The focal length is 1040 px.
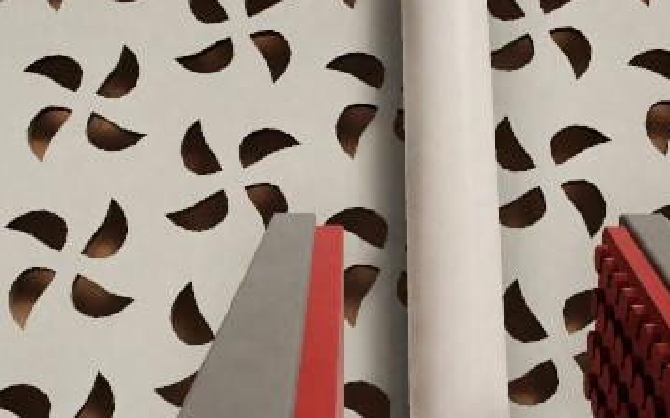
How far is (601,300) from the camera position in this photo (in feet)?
0.36

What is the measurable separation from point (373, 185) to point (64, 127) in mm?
45

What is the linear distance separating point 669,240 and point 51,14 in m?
0.10

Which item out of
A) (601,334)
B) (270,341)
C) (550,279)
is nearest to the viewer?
(270,341)

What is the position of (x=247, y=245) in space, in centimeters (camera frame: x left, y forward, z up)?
(1.2, 14.3, -0.5)

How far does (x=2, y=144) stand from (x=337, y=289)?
7.3 cm

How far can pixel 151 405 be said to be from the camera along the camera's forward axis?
0.14 meters

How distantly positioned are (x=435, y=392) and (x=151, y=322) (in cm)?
4.0

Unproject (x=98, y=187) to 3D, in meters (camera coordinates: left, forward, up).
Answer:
(0.033, 0.147, 0.003)

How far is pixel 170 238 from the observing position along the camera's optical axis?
144mm

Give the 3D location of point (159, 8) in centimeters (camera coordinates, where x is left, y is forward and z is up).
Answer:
(2.6, 15.6, 3.0)

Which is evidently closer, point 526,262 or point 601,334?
point 601,334

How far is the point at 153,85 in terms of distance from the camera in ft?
0.50

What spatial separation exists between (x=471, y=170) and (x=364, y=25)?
33mm

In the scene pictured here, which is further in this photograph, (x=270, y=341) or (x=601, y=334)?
(x=601, y=334)

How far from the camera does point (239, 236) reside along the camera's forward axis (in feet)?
0.47

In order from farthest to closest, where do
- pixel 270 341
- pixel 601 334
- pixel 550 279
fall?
pixel 550 279 → pixel 601 334 → pixel 270 341

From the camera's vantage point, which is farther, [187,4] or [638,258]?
[187,4]

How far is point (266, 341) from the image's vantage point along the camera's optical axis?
0.276 ft

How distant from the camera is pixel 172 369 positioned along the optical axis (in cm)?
13.8

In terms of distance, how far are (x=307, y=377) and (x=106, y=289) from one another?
6.8 centimetres

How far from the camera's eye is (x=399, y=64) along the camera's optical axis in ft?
0.50

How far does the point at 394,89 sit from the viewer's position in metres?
0.15
